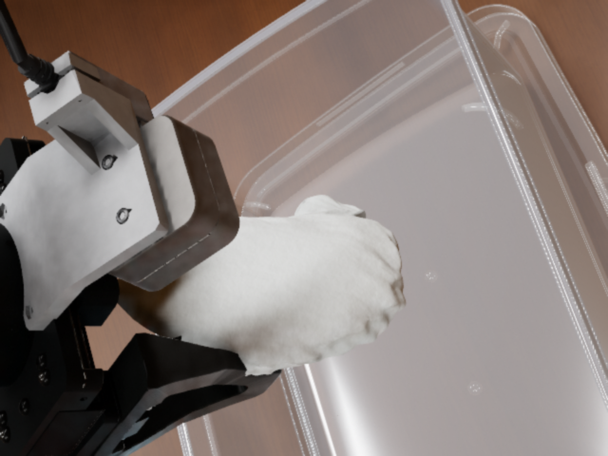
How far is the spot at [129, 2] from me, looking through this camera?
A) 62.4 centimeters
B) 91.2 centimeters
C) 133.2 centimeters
B
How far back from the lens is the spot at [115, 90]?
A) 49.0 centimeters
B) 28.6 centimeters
A
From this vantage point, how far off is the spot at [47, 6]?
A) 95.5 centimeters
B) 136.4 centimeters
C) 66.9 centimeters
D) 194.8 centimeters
A
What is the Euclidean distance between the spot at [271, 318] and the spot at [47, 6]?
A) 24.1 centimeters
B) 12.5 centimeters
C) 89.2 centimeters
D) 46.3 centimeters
D
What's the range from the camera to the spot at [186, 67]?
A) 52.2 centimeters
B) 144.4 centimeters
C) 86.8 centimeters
C
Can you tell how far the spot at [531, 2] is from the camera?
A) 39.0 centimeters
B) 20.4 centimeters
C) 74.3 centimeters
C
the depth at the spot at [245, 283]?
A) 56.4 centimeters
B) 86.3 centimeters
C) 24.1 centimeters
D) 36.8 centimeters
A
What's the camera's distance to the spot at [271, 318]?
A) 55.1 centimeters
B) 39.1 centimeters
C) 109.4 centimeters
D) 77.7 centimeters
A
